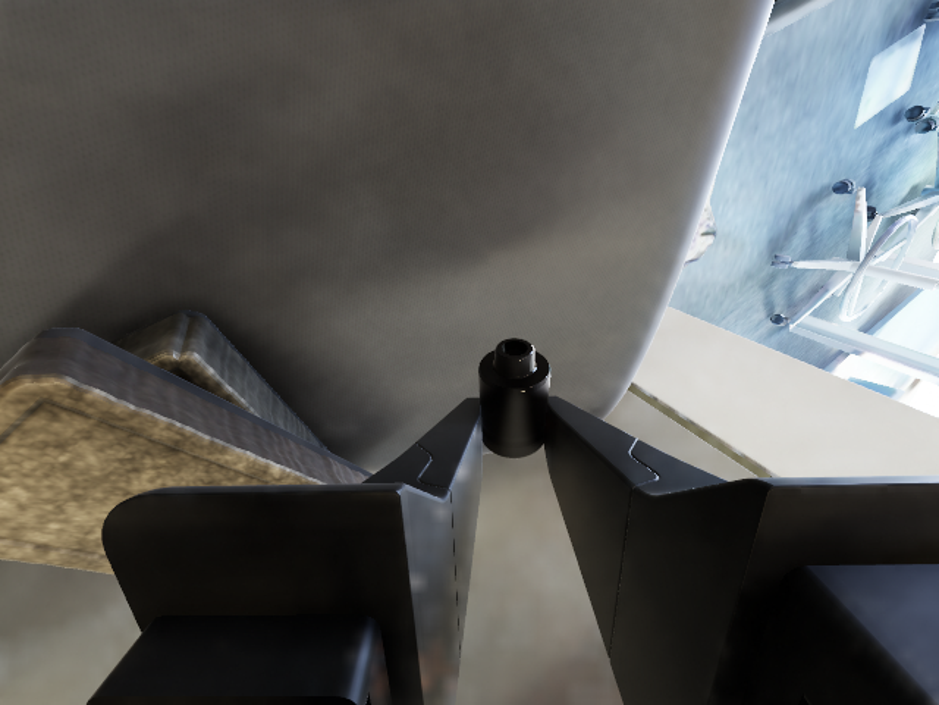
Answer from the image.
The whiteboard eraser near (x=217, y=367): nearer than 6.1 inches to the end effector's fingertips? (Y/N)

Y

